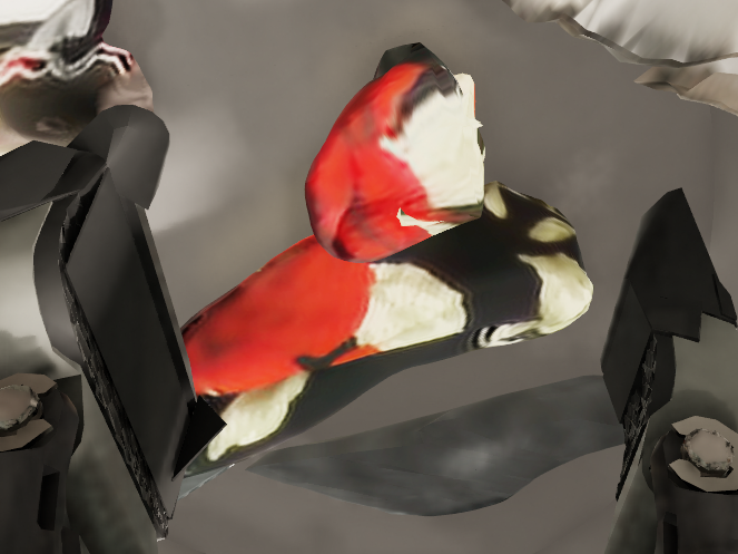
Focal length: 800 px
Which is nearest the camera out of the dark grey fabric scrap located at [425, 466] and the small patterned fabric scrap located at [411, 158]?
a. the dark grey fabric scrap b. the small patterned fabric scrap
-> b
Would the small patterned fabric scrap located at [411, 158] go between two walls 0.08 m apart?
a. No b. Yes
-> b
